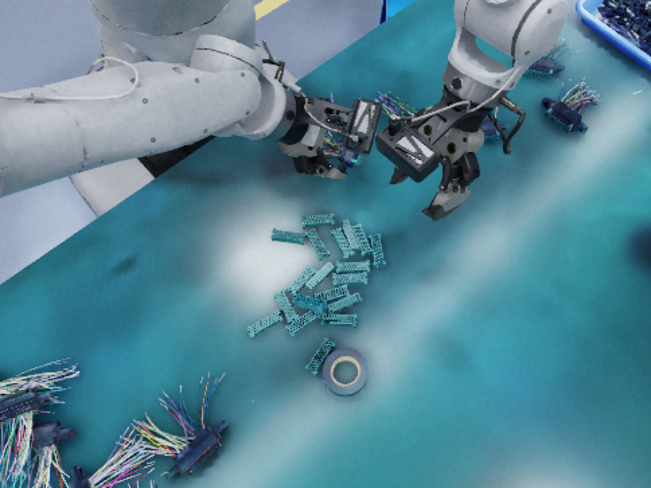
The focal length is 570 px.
distance from the dark wired connector at (8, 414) to the electrical connector at (210, 442) is roughly 256 millimeters
The estimated depth of the electrical connector at (210, 442) from the camera is 756 millimeters.
Depth comparison of the dark wired connector at (8, 414) and point (495, 200): the farther is point (495, 200).
The vector from point (488, 210) to point (495, 200) has a length of 21 millimeters.
Measured from the camera, point (568, 203) is 892 millimeters away.
In camera coordinates, point (384, 249) has a depth of 878 millimeters.
The camera is separated from point (452, 319) by 827 millimeters.
Point (609, 2) appears at a camera distance of 1028 millimeters.
